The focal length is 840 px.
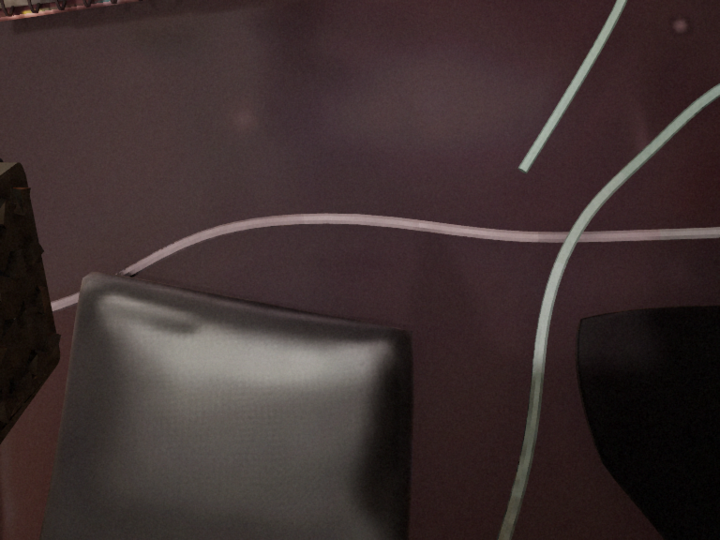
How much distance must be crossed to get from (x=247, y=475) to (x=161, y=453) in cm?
2.5

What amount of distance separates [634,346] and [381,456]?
0.082m

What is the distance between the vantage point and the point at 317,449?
230mm

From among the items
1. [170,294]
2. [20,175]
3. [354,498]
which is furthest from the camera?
[170,294]

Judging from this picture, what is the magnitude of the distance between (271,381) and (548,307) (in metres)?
0.086

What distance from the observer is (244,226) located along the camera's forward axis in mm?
267

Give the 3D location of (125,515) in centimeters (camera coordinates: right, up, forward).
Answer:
(-6.4, -6.7, 22.8)

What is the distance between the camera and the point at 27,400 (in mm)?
91

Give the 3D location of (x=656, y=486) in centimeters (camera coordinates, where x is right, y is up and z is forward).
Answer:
(8.3, -6.1, 23.5)

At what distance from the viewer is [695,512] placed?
234 millimetres

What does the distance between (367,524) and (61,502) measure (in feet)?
0.277

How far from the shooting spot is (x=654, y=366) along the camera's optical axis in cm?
24.5

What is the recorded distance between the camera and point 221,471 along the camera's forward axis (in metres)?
0.231

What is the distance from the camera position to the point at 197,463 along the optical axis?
231 millimetres

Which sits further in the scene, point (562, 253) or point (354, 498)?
point (562, 253)

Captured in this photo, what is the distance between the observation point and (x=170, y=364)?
0.239 metres

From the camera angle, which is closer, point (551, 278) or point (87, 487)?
point (87, 487)
